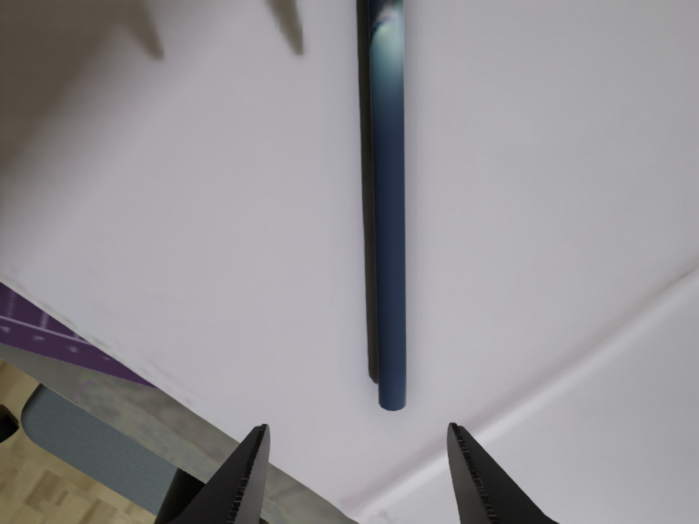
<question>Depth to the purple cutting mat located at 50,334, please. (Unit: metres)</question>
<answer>0.159 m</answer>
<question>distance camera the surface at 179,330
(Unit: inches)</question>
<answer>6.2 in</answer>
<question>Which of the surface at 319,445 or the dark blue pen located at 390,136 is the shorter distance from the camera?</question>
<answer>the dark blue pen located at 390,136</answer>
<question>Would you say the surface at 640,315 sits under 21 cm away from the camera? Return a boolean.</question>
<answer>true</answer>
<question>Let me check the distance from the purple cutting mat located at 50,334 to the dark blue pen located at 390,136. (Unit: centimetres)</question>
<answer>11.8 cm</answer>
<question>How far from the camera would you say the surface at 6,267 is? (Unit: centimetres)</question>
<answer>15.1 cm</answer>
